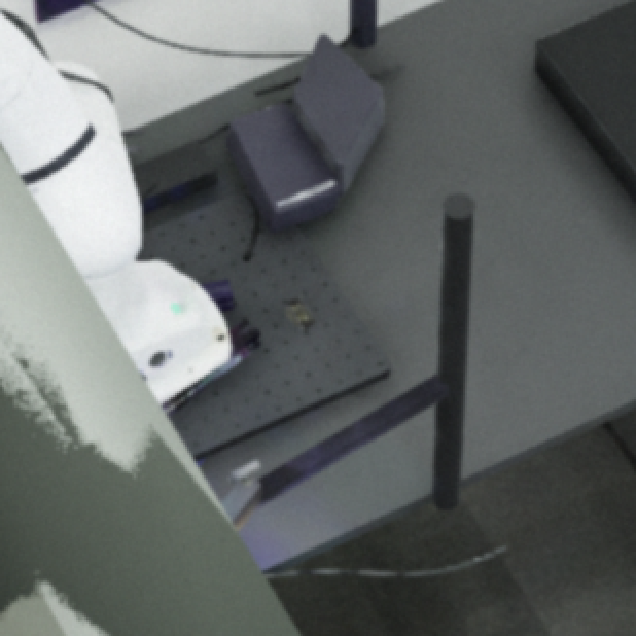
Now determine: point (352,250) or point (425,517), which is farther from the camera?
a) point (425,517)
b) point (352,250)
a
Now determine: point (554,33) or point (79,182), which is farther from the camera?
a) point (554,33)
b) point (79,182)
a
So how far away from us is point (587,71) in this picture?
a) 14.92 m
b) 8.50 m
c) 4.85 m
c
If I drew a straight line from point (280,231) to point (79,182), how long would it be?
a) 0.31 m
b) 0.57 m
b
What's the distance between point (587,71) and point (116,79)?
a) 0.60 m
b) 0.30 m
a
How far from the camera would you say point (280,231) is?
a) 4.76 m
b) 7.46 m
a
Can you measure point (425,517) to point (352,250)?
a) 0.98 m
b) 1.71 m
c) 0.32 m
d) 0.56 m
a
